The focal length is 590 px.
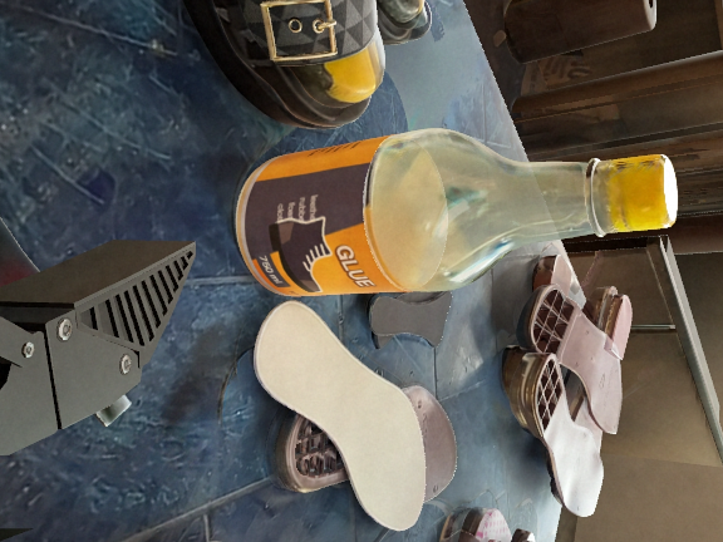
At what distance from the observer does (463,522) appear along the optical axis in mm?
552

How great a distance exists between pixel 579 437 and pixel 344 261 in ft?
1.64

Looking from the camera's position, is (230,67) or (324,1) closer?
(324,1)

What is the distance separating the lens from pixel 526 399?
23.06 inches

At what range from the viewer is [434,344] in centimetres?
54.2

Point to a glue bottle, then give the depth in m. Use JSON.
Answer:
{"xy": [299, 223], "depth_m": 0.332}

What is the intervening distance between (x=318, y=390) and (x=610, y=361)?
0.51 metres

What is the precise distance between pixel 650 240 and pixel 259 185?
1.14m

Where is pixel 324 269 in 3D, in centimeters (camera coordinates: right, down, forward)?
(-2.0, -0.1, 33.6)

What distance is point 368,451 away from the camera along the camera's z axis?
44.2 cm

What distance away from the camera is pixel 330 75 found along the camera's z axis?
0.36 meters

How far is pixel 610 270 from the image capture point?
1387mm

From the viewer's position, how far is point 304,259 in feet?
1.11

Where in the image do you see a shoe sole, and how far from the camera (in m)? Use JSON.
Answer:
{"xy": [309, 467], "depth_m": 0.399}

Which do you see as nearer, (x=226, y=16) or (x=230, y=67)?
(x=226, y=16)

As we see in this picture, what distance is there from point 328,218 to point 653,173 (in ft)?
0.53

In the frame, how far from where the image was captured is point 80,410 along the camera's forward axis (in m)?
0.14

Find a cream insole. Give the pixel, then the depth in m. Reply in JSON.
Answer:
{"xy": [324, 385], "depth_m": 0.407}

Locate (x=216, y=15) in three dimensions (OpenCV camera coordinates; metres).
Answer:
(-0.081, -0.144, 0.341)
